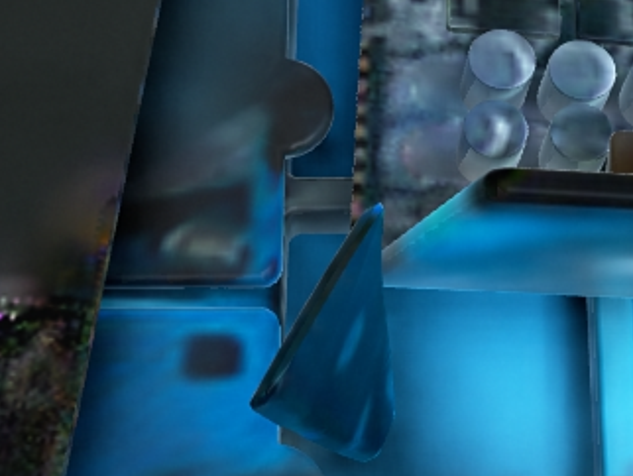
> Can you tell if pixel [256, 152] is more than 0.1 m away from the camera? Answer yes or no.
yes
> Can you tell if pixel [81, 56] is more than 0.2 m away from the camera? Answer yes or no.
no
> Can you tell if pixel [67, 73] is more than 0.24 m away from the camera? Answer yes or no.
no
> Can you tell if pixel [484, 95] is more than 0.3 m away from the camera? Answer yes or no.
no
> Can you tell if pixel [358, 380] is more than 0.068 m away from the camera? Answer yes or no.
yes
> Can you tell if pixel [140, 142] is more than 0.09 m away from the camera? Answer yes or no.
yes
